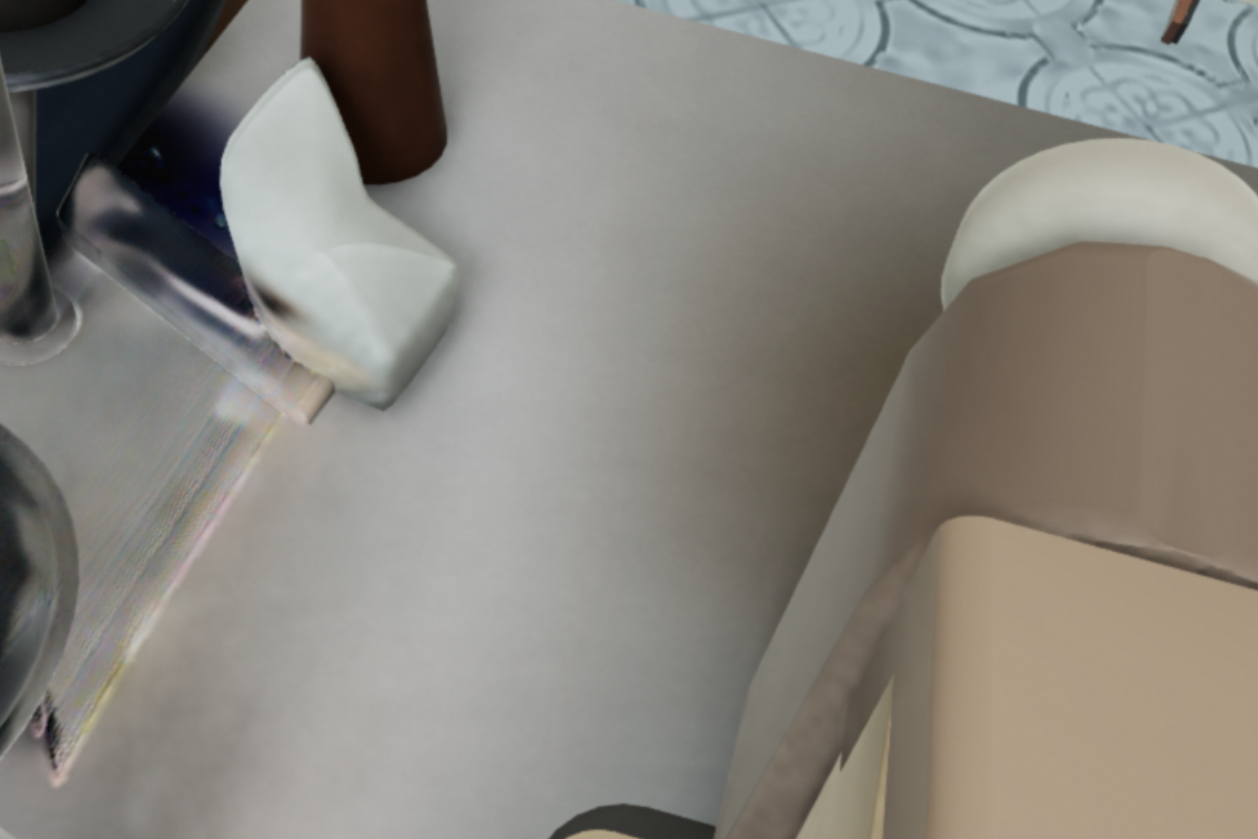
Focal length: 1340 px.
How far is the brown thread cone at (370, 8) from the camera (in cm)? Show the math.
Physical size ≈ 4.7 cm
Opposite edges: (301, 20), (426, 0)
Size in the image = sqrt((426 - 301)^2 + (20 - 0)^2) = 127 px
Depth = focal length * physical size / size in the image = 1340 * 4.7 / 127 = 49.6 cm
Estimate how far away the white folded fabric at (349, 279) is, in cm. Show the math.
Physical size ≈ 10.8 cm
Opposite edges: (239, 123), (416, 373)
Size in the image = sqrt((416 - 239)^2 + (373 - 123)^2) = 306 px
Depth = focal length * physical size / size in the image = 1340 * 10.8 / 306 = 47.3 cm
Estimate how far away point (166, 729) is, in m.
0.39
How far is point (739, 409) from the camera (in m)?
0.49
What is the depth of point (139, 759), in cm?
38.4
